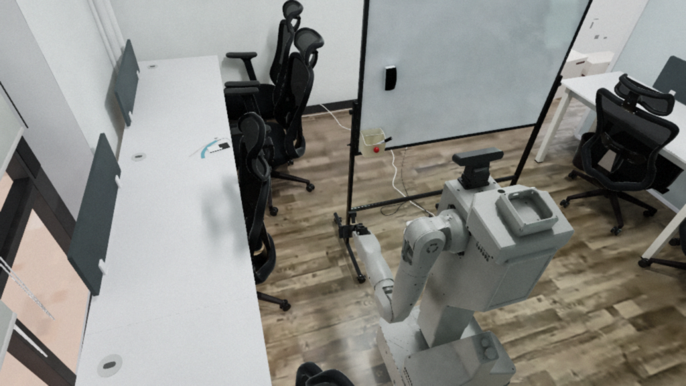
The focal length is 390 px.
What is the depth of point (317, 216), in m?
2.911
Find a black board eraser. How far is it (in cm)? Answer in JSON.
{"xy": [390, 76], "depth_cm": 180.8}
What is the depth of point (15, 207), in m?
1.605
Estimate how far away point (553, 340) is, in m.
2.230
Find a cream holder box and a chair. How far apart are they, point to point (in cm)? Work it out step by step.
Cream holder box: at (375, 149), depth ~ 197.7 cm
Chair: at (254, 139), depth ~ 159.3 cm
Gap across the image ~ 52.9 cm
Depth gap = 197.7 - 159.3 = 38.4 cm
Straight-line distance = sqrt(gap across the image**2 + depth gap**2) = sqrt(52.9**2 + 38.4**2) = 65.4 cm
